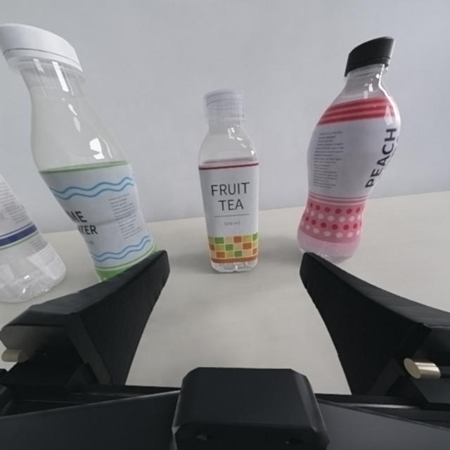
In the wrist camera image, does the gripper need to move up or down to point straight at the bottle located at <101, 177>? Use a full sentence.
To aim directly at the bottle located at <101, 177>, the end effector must shift, in its own camera frame, up.

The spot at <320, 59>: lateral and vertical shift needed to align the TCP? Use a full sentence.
For a straight-on approach to the spot at <320, 59>, shift the end effector 5.8 inches right and 9.0 inches up.

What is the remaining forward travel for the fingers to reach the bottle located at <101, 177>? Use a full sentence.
The fingertips would come level with the bottle located at <101, 177> after a forward move of 1.4 inches.

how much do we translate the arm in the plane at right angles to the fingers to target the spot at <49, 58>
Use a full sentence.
The planar move that aligns the end effector with the spot at <49, 58> is 5.0 inches left and 5.2 inches up.

